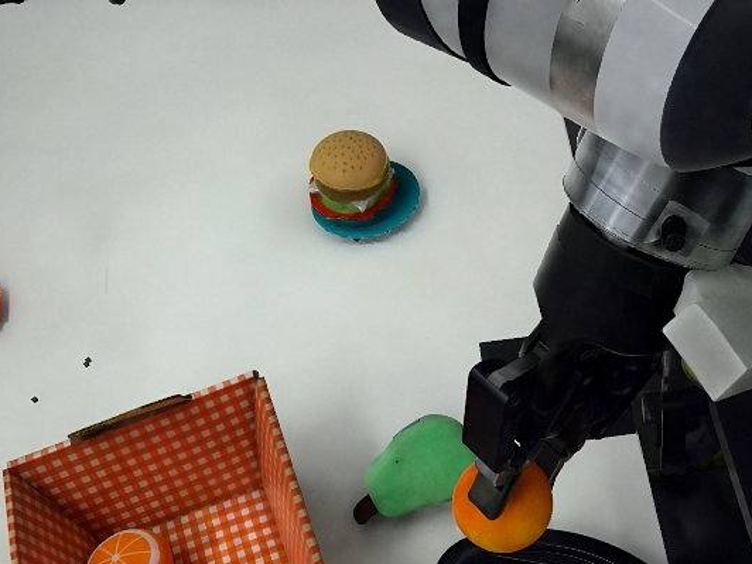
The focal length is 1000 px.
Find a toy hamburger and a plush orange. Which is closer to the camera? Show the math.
Toy hamburger: at (365, 167), depth ~ 84.9 cm
Plush orange: at (516, 525), depth ~ 54.7 cm
Compare the depths: 54.7 < 84.9
Closer to the camera: plush orange
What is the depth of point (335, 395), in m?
0.787
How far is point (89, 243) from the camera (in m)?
0.926
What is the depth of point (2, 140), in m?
1.036
